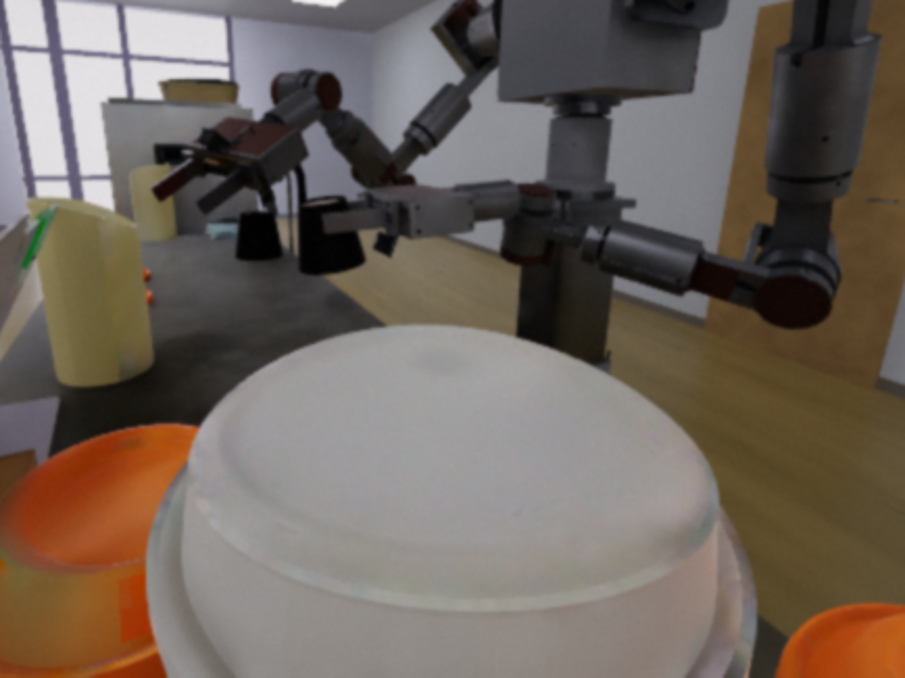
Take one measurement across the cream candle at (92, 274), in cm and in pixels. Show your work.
Physical size ~ 15.6 cm
Opposite edges: (79, 200), (111, 383)
Apparent size = sqrt((111 - 79)**2 + (383 - 200)**2) = 186 px
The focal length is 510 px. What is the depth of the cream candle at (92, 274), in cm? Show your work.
Depth = focal length * physical size / apparent size = 510 * 15.6 / 186 = 42.8 cm
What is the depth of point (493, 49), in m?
1.053
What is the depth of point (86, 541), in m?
0.129
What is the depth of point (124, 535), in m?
0.132
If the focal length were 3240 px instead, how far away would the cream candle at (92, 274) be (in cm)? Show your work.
Depth = focal length * physical size / apparent size = 3240 * 15.6 / 186 = 271.7 cm
